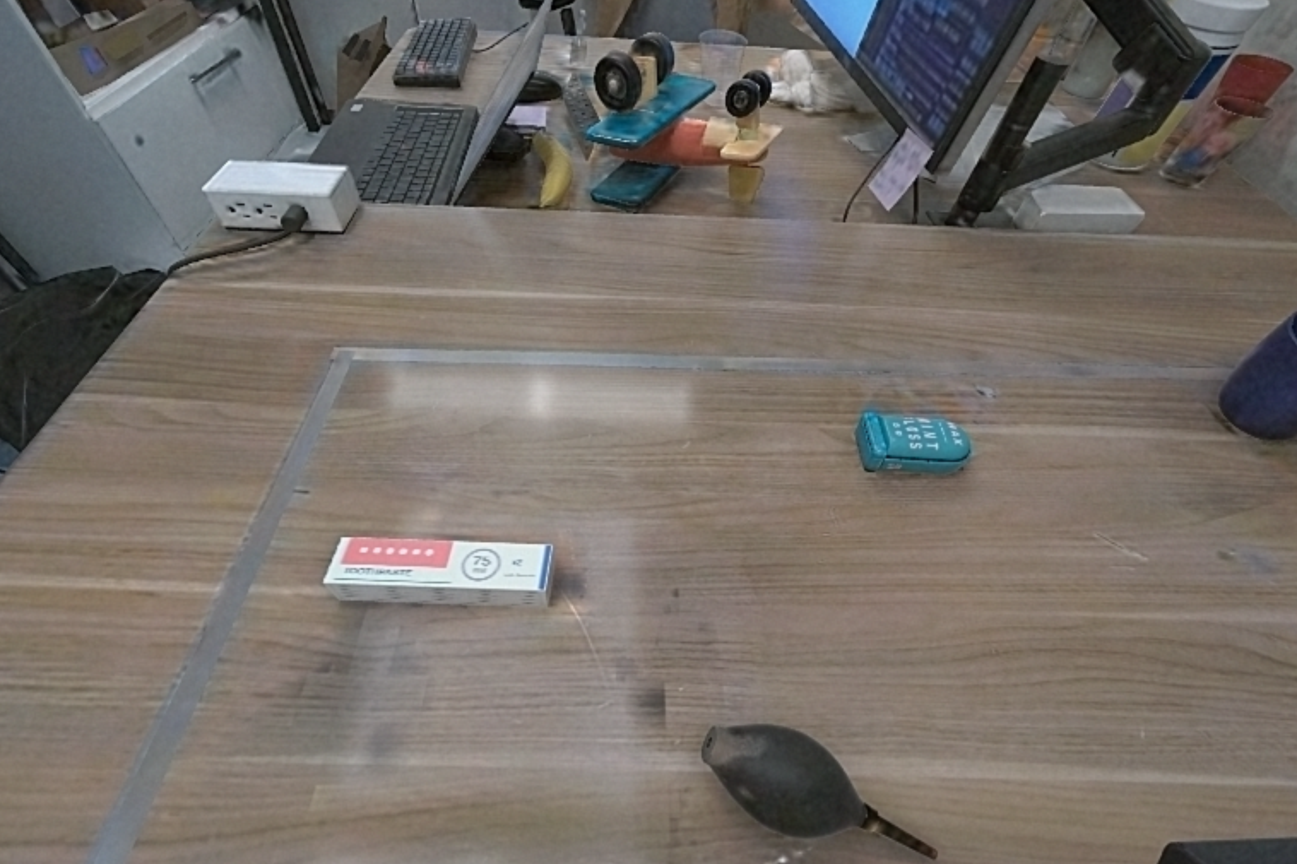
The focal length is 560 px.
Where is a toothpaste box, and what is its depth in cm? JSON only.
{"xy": [361, 567], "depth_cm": 37.5}
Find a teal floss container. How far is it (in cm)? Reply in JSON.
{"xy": [904, 433], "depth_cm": 45.7}
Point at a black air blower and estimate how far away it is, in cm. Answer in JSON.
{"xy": [793, 784], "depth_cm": 28.6}
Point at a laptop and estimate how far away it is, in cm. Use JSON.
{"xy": [414, 158], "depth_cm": 81.2}
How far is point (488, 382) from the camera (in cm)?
51.9
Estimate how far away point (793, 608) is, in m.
0.400
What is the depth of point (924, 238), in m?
0.689
